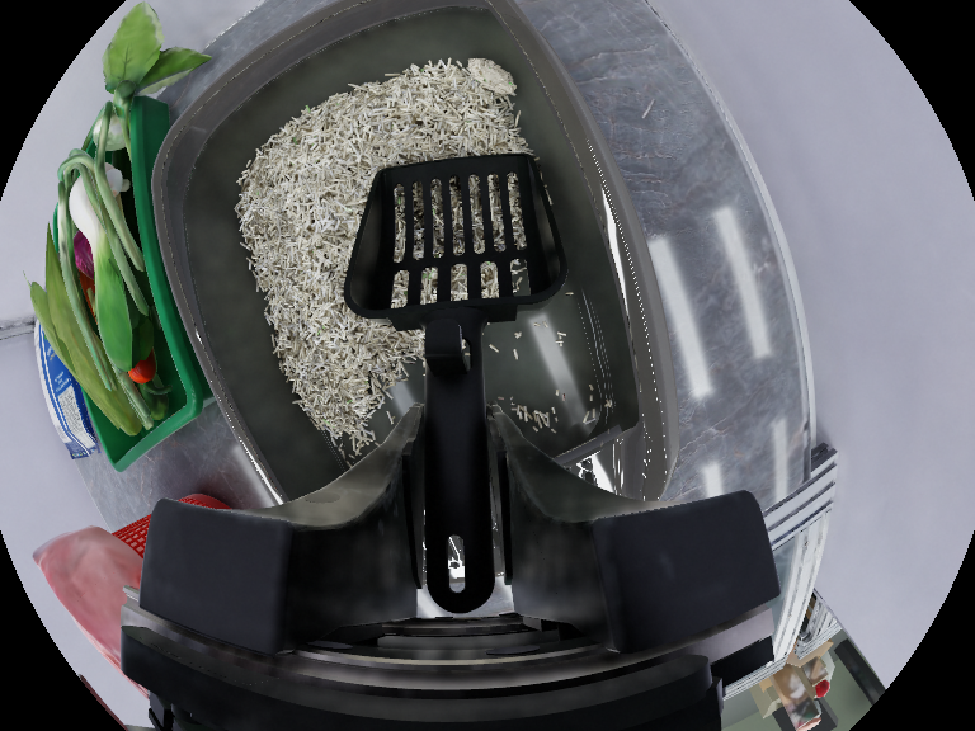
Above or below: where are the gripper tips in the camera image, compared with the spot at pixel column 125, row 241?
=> Below
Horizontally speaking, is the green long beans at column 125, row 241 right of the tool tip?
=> No
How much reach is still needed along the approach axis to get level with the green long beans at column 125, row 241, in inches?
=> Roughly 4.8 inches
